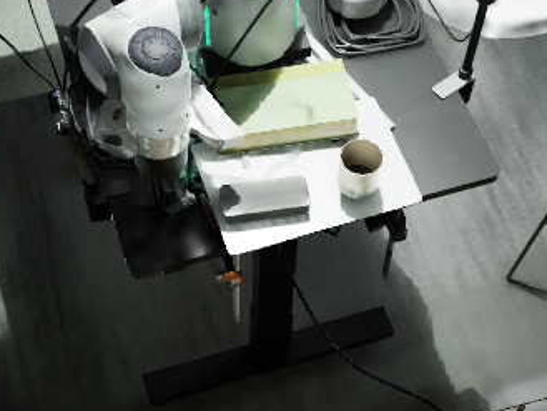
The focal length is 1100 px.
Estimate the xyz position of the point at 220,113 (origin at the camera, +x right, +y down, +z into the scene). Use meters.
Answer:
(-0.075, -0.129, 1.543)

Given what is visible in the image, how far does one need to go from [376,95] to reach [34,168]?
1317 millimetres

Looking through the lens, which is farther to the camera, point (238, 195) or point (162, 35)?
point (238, 195)

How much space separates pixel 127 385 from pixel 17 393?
25.5 centimetres

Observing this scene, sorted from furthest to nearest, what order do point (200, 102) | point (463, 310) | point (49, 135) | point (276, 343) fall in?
point (49, 135) > point (463, 310) > point (276, 343) > point (200, 102)

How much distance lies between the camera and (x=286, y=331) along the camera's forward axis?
2350mm

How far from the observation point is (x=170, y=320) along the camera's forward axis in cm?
261.3

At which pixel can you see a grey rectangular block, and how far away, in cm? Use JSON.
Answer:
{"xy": [271, 205], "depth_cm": 158.5}

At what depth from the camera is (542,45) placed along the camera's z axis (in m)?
3.10

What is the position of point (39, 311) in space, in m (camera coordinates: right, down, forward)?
(-0.567, 0.257, 2.621)

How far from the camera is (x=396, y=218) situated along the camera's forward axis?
170.4cm

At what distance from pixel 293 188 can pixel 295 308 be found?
3.510 ft

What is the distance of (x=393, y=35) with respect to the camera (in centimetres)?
185.4

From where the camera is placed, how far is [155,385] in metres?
2.43

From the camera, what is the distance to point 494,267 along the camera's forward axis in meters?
2.71

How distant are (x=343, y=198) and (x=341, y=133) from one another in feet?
0.35

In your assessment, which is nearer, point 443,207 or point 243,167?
point 243,167

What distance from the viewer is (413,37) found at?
73.33 inches
